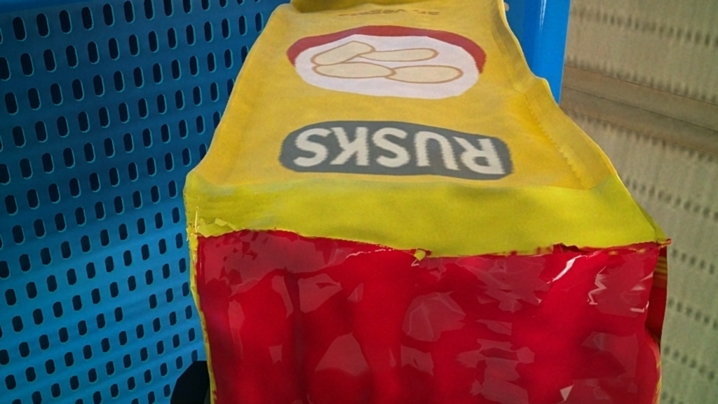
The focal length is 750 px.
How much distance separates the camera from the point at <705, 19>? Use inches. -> 33.1 in
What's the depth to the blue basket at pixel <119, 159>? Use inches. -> 11.1 in
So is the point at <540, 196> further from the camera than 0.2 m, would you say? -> no
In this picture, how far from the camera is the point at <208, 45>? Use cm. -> 28.9 cm
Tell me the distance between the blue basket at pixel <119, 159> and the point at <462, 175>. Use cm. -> 20.4 cm
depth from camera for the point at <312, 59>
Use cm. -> 17.1 cm
